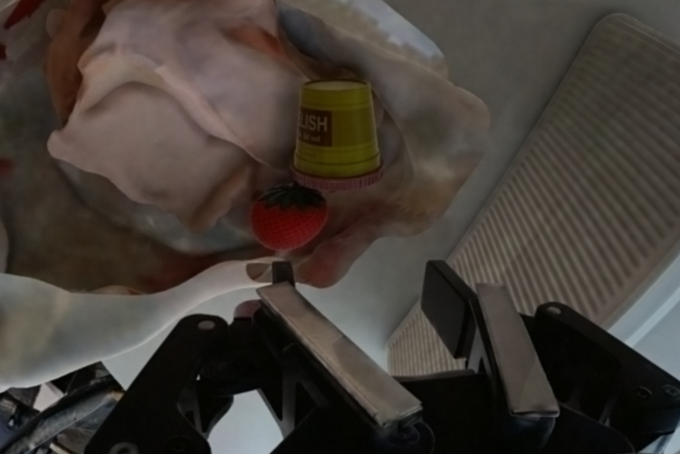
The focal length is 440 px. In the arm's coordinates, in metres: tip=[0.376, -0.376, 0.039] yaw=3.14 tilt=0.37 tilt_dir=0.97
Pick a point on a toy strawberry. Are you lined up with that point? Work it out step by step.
Toy strawberry: at (284, 217)
Going straight down, the gripper lands at: (364, 163)
Offset right in the picture: about -0.040 m
Offset up in the picture: about -0.017 m
Picture right, in the arm's axes = (cos(yaw), sin(yaw)) = (cos(3.14), sin(3.14)) = (-1.000, 0.002)
Picture up, in the arm's axes = (-sin(yaw), cos(yaw)) = (-0.002, -1.000)
Move = offset right * picture right + offset up * picture up = -0.040 * (-1.000, 0.002) + (-0.017) * (-0.002, -1.000) = (0.040, 0.017) m
Target = tip + move = (0.376, -0.376) + (0.040, 0.017) = (0.416, -0.359) m
Distance to move = sqrt(0.040^2 + 0.017^2) = 0.043 m
Lined up (within 0.02 m)? 0.043 >= 0.02, so no
